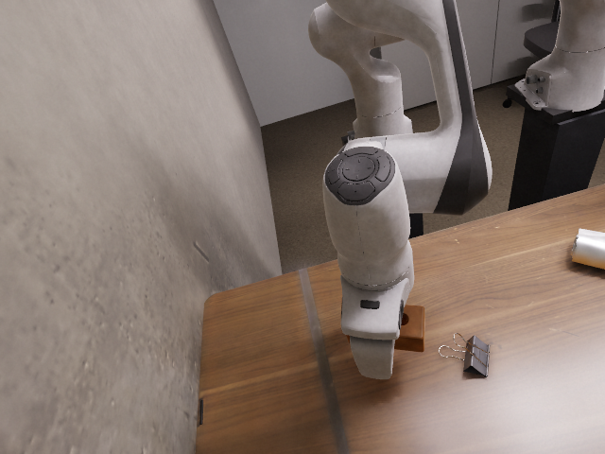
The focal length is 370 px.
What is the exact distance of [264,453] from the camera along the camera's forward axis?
55.5 centimetres

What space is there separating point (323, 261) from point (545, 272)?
4.486ft

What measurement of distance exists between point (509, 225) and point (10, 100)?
32.45 inches

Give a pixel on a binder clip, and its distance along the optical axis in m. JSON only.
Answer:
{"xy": [479, 357], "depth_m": 0.564}

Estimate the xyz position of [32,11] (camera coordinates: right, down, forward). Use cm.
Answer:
(-36.9, -29.4, 51.0)

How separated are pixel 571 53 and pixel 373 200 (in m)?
0.856

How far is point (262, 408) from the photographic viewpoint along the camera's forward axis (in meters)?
0.604

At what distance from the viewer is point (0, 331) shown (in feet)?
1.065

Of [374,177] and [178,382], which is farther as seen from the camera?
[178,382]

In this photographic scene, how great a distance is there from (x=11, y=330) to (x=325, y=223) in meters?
1.901

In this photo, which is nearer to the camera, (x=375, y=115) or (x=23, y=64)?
(x=23, y=64)

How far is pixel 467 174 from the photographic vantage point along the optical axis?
1.280ft

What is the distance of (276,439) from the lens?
565mm

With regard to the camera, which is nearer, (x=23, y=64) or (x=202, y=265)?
(x=23, y=64)

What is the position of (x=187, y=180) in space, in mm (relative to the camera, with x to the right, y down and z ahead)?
(-287, -117, 933)

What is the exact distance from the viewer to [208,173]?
1142 millimetres

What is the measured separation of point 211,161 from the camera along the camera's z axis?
122.2cm

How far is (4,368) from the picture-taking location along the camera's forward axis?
31.8 cm
